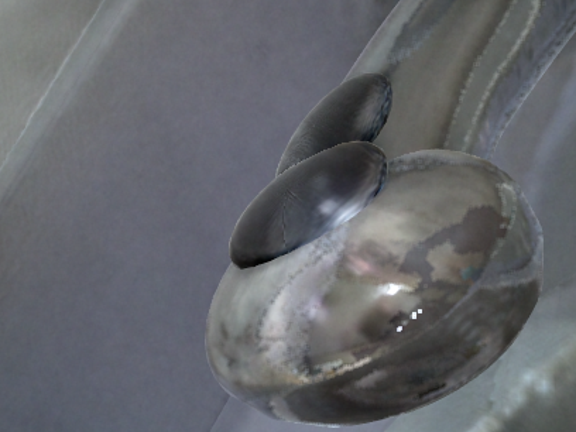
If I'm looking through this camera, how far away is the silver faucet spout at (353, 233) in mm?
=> 489 mm.
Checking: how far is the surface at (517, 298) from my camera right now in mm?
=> 492 mm.
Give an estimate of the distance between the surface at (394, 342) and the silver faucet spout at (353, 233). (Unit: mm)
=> 18 mm.
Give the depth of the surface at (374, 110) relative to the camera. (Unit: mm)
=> 515 mm.
